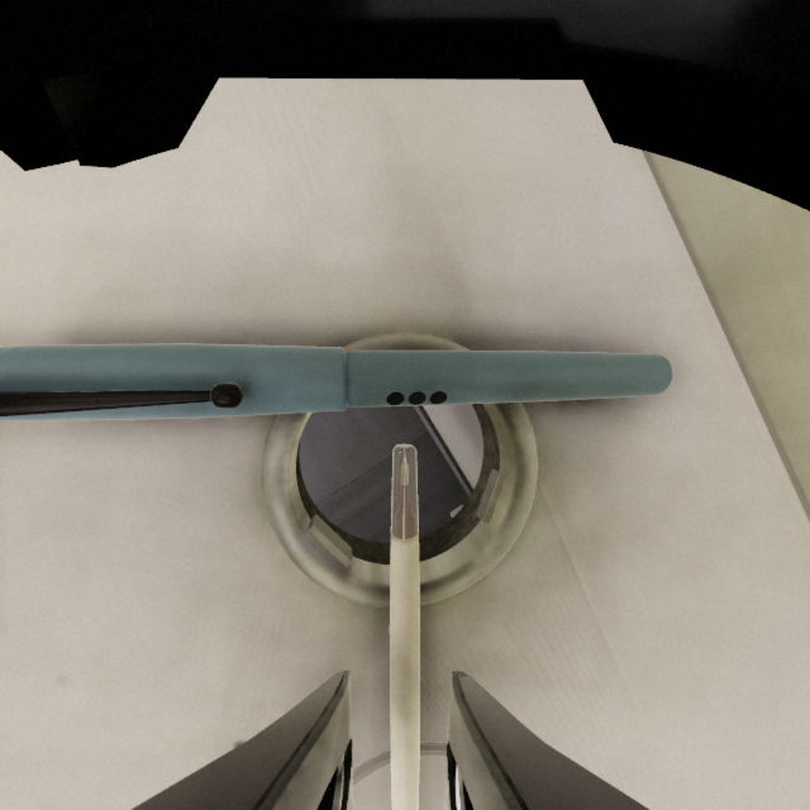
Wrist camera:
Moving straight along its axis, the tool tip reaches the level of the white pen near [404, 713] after 0.7 cm.
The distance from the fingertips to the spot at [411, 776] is 2.6 cm.
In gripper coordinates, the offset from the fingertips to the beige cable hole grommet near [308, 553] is 2.2 cm left, 3.0 cm up and 0.7 cm forward.
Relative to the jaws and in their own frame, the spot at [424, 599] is 0.7 cm right, 1.6 cm up and 1.3 cm forward.
